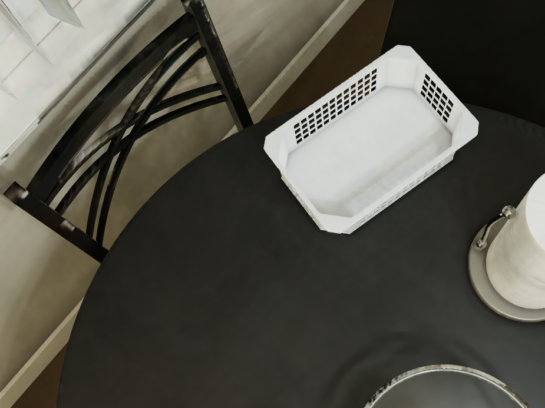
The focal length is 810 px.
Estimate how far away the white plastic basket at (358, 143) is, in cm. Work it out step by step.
Actual size ≈ 29.3 cm
Edges: (294, 195), (445, 85)
Apparent size = √((445 − 294)² + (195 − 85)²) = 187 px
Distance from the camera = focal length × actual size / apparent size = 810 × 29.3 / 187 = 126.9 cm
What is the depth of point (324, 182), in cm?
132.1
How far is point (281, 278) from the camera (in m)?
1.28
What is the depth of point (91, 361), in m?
1.27
